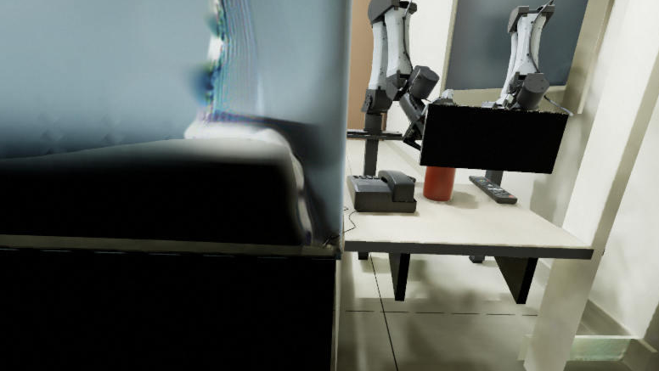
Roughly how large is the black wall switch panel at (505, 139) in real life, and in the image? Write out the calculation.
Physical size ~ 22.7 cm
Edges: (423, 134), (560, 144)
Size in the image = sqrt((560 - 423)**2 + (144 - 134)**2) = 137 px
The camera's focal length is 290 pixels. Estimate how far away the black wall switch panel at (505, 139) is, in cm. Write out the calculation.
Depth = focal length * physical size / size in the image = 290 * 22.7 / 137 = 48.1 cm
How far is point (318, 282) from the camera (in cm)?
53.6
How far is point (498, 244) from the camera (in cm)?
52.0
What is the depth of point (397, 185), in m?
0.617
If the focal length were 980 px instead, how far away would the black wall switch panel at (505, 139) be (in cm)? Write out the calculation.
Depth = focal length * physical size / size in the image = 980 * 22.7 / 137 = 162.4 cm
